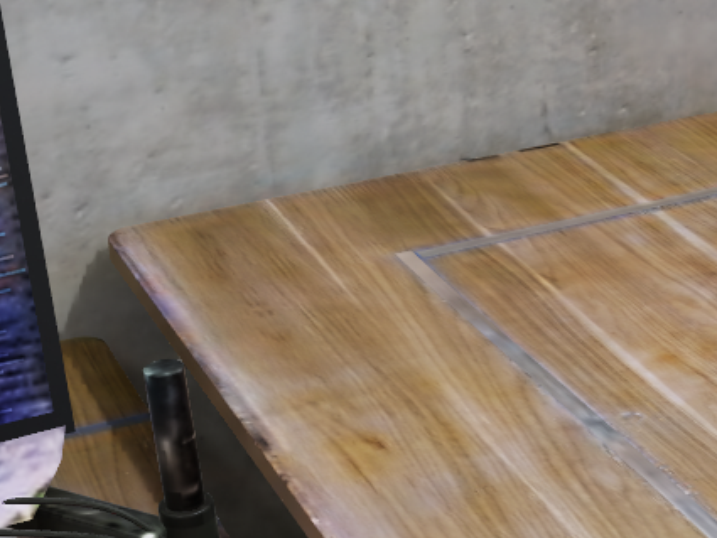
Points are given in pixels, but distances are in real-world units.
measured distance the point at <135, 10> to the point at <245, 112>:
0.17m
the point at <245, 112> distance from viewpoint:
2.57m
the point at <66, 66> depth (from camera):
2.49m
farther object (the point at <522, 356> | the point at <589, 113>):
the point at <589, 113>
camera range to the point at <660, 255>:
2.38m
the point at <135, 10> z-depth:
2.49m
the point at <675, 339> z-depth:
2.20m
